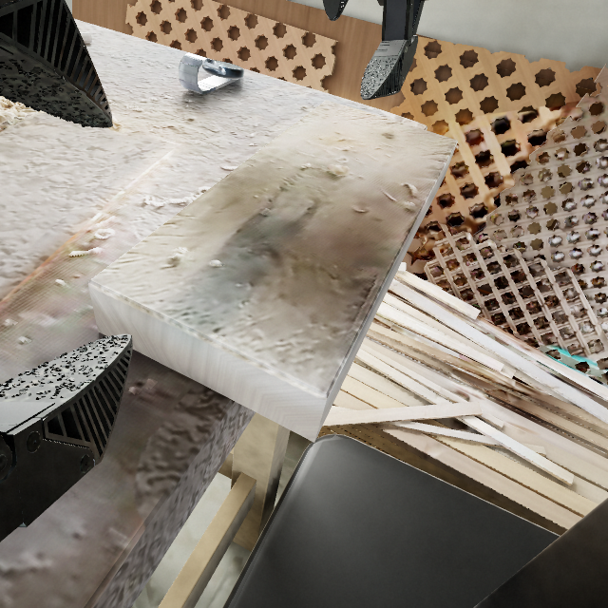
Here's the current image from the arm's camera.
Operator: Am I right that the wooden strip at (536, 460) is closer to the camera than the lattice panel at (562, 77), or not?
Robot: yes
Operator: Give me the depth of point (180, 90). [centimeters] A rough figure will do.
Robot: 48 cm
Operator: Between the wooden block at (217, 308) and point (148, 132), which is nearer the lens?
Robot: the wooden block at (217, 308)
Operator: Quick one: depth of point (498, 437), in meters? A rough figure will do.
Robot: 1.03 m
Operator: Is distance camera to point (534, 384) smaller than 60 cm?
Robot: no
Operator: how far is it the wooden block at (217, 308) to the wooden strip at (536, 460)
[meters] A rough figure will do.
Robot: 1.00 m
